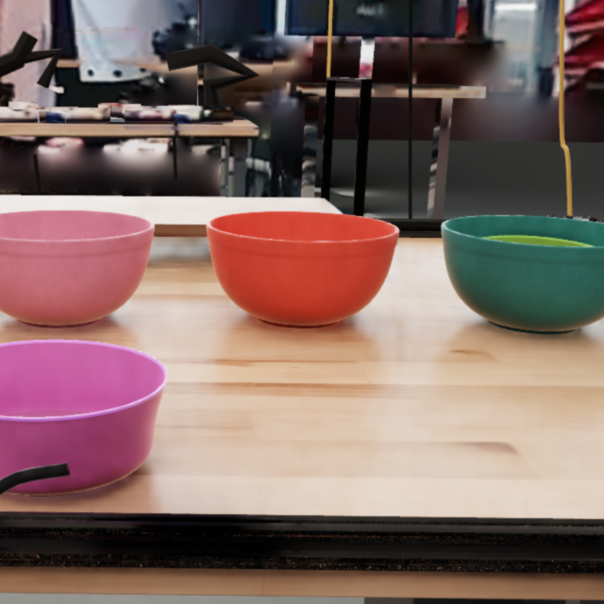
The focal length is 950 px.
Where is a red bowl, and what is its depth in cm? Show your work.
Position in the image: (310, 276)
Endpoints: (214, 269), (388, 269)
Apparent size = 388 - 214 = 174 px
Actual size: about 12.9 cm
Distance from the camera = focal length * actual size / apparent size = 950 * 12.9 / 174 = 70.4 cm
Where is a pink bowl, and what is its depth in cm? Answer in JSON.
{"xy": [49, 288], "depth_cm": 66.7}
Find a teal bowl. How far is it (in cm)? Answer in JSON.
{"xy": [526, 276], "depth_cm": 66.8}
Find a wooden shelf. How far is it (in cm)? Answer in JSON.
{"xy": [188, 219], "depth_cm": 93.4}
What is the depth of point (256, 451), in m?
0.49
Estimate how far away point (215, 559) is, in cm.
39.6
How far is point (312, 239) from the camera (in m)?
0.80
